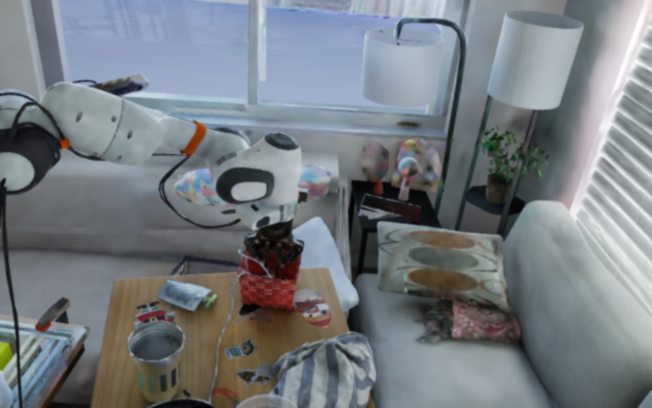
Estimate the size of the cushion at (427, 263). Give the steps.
Actual size: about 45.8 cm
Opposite edges: (378, 258), (503, 273)
Apparent size = sqrt((503 - 378)^2 + (273 - 258)^2) = 126 px
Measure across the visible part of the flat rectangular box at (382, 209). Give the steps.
Actual size: about 25.7 cm
Opposite edges: (360, 204), (420, 218)
Apparent size = sqrt((420 - 360)^2 + (218 - 204)^2) = 62 px
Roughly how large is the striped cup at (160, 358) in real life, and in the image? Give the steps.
Actual size: about 14.1 cm
Opposite edges: (149, 322), (173, 396)
Apparent size = sqrt((173 - 149)^2 + (396 - 322)^2) = 78 px
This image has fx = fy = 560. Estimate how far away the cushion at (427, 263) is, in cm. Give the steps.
Distance from the camera = focal length * actual size / apparent size = 560 * 45.8 / 126 = 203.6 cm
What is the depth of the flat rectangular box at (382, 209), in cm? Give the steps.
Distance from the camera = focal length * actual size / apparent size = 560 * 25.7 / 62 = 232.1 cm
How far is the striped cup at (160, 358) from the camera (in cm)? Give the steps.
Distance from the camera = focal length * actual size / apparent size = 560 * 14.1 / 78 = 101.2 cm
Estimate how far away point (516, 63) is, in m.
2.044
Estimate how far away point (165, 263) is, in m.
2.425
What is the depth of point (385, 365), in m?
1.836
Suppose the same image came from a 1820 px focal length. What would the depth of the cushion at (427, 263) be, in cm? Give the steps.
Distance from the camera = focal length * actual size / apparent size = 1820 * 45.8 / 126 = 661.6 cm
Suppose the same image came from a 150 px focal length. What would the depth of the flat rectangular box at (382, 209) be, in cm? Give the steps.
Distance from the camera = focal length * actual size / apparent size = 150 * 25.7 / 62 = 62.2 cm
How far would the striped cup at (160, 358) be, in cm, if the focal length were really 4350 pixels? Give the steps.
Distance from the camera = focal length * actual size / apparent size = 4350 * 14.1 / 78 = 786.3 cm
